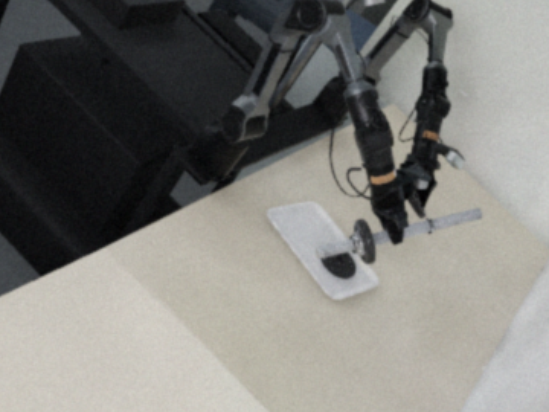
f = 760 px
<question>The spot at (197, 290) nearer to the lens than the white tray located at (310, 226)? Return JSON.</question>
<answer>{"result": true}</answer>
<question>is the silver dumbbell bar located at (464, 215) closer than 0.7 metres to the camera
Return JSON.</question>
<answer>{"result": false}</answer>
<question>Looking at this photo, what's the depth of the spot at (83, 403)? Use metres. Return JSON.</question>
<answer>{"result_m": 1.13}</answer>
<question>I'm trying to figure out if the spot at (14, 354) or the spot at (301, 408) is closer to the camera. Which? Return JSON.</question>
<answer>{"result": "spot at (14, 354)"}</answer>
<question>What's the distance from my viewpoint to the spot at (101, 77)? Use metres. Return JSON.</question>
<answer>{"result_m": 2.16}</answer>
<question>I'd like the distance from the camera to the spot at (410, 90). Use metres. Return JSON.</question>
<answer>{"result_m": 2.52}</answer>
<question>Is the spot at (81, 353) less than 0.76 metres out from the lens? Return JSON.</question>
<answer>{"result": false}</answer>
